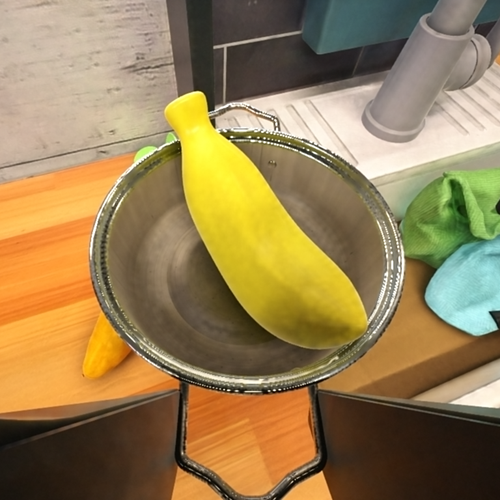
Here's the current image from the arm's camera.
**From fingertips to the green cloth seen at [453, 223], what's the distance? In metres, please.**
0.258

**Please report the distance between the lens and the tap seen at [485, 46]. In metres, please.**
0.217

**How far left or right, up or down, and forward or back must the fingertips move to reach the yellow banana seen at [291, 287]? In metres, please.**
right 0.013, up 0.034 and forward 0.006

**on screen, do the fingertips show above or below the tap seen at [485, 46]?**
below

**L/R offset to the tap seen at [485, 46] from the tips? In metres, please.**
right 0.178

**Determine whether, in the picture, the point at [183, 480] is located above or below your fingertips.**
below

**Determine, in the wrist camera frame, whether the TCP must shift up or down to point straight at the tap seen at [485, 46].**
up

